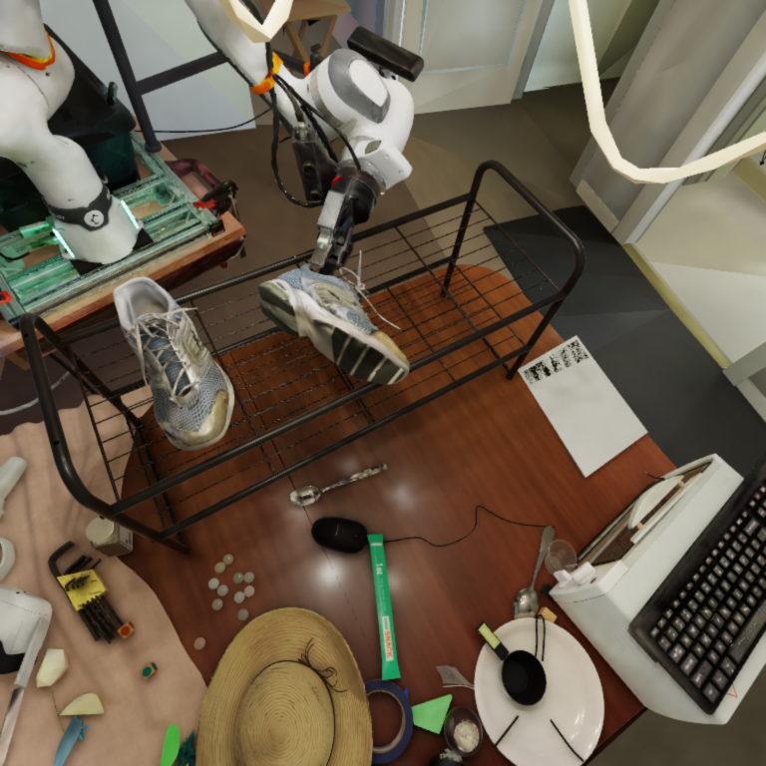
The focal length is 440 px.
Distance of the long green wrapped snack at [380, 578] relative to the grey blue trainer at [332, 297], in centimetres? Format: JSON
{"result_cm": 51.2}
closest to cam between the grey blue trainer at [332, 297] and the black metal rack at [62, 450]? Format: JSON
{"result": "black metal rack"}
Determine the distance from the black metal rack at [62, 450] to the white toaster oven at [605, 574]. Measure in centimetres. Format: JSON
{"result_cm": 75.7}
Which is the far one, the white toaster oven at [605, 574] or the long green wrapped snack at [380, 578]? Format: JSON
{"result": "long green wrapped snack"}
Give an estimate of the overall length of the grey blue trainer at [332, 297]. Measure in centimetres. Format: JSON
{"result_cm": 24.8}
